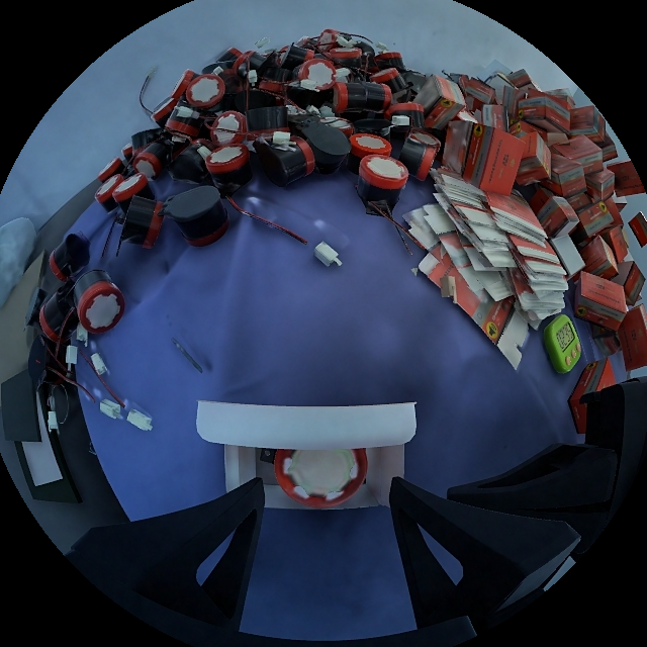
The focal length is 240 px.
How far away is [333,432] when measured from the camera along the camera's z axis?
73 millimetres

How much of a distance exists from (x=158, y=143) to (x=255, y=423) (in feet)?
1.305

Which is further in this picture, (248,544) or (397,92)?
(397,92)

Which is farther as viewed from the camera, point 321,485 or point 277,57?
point 277,57

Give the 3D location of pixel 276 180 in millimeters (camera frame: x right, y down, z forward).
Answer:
(-53, -161, 234)

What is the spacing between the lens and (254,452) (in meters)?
0.147

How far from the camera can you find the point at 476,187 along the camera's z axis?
8.32 inches

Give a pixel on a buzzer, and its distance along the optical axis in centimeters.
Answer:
[289, 153], 20.0 centimeters

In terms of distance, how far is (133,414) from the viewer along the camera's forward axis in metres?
0.140

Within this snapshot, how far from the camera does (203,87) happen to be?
0.559 ft

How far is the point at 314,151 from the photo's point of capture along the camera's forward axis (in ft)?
0.698

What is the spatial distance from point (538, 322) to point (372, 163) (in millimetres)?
251

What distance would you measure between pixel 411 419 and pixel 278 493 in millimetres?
110

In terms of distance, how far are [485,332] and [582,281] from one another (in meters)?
0.210

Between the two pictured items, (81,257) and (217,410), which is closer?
(217,410)

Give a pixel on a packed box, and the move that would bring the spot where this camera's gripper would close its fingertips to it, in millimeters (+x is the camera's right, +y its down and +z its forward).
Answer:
(592,303), offset (344, -97, 80)

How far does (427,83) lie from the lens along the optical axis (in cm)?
20.0

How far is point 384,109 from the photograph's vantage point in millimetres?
246

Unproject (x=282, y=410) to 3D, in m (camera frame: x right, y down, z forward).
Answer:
(-0.014, 0.029, 0.076)
